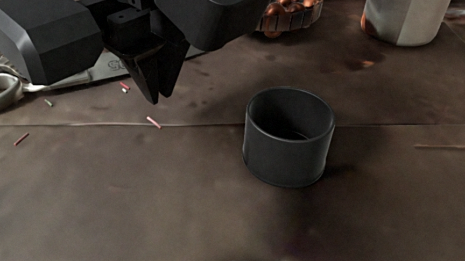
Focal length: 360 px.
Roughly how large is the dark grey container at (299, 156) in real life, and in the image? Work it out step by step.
Real size ≈ 7.3 cm
Edges: (274, 186), (297, 88)
Size in pixels = √((297 − 274)² + (186 − 88)²) = 101 px
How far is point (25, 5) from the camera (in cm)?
19.1
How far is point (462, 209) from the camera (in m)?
0.230
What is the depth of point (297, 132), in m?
0.286
